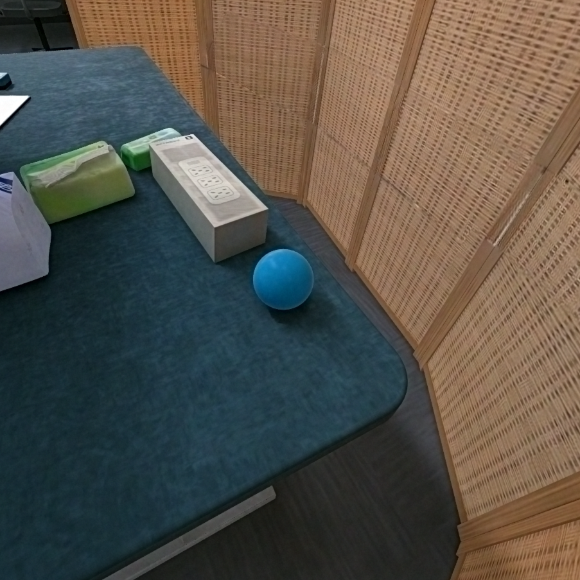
Compute the norm of the vector from pixel x=57, y=467 to the long grey white box at x=188, y=173.
about 368 millimeters
Give me the range from the camera to the long grey white box at x=188, y=173.
about 472 millimeters
Estimate depth: the yellow green tissue pack at x=98, y=183.
about 468 millimeters
Am I right that pixel x=77, y=500 is closer to the camera than pixel x=439, y=518, or not? Yes or no?
yes
